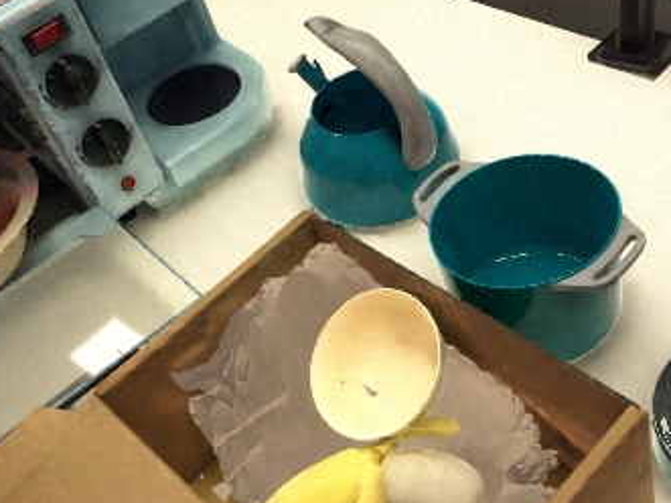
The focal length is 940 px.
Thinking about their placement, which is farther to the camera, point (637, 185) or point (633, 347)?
point (637, 185)

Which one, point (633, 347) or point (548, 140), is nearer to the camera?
point (633, 347)

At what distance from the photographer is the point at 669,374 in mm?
500

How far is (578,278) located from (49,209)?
1.386 feet

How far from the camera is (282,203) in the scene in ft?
2.413

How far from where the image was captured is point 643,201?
64.1cm

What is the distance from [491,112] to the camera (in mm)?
750

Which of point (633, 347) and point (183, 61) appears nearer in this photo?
point (633, 347)

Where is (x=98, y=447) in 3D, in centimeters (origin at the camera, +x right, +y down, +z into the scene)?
(-11.8, 9.8, 47.3)

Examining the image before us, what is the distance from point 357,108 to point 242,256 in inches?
5.98

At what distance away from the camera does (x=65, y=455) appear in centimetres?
47.7

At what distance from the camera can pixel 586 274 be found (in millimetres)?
501

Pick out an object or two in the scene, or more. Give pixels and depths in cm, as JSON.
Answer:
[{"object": "teal pot", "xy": [491, 246], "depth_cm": 62.7}, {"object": "teal kettle", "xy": [347, 157], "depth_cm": 66.0}, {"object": "cream bowl", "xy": [414, 341], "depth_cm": 52.1}]

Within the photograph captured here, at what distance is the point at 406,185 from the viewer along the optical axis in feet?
2.185

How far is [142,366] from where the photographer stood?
50.4 centimetres

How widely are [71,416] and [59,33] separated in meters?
0.265

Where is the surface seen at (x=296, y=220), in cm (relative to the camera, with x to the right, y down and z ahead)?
(-2.2, -1.8, 54.2)

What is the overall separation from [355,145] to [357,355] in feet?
0.601
